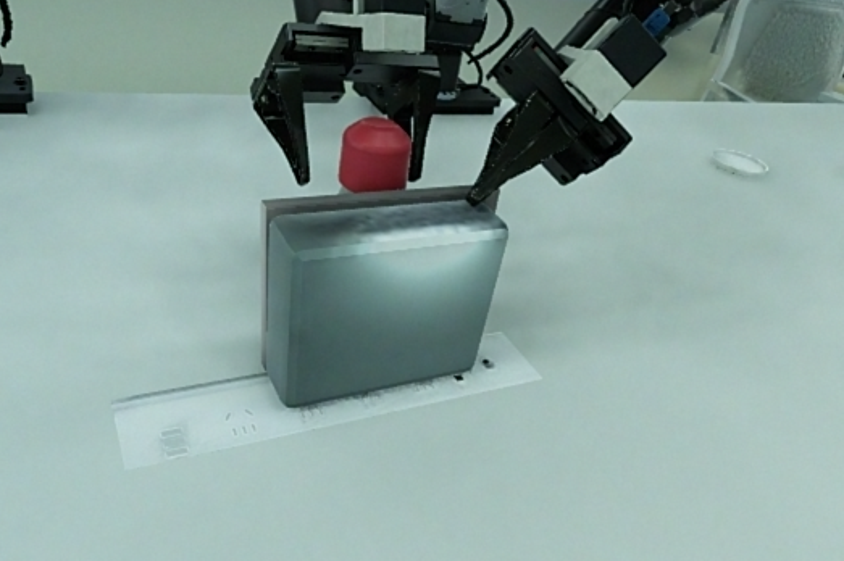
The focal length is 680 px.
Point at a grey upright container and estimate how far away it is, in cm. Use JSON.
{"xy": [404, 294], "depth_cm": 44.4}
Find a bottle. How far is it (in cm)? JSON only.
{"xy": [386, 150], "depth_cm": 45.2}
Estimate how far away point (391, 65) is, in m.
0.479
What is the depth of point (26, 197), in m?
0.635
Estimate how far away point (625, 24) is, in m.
0.358
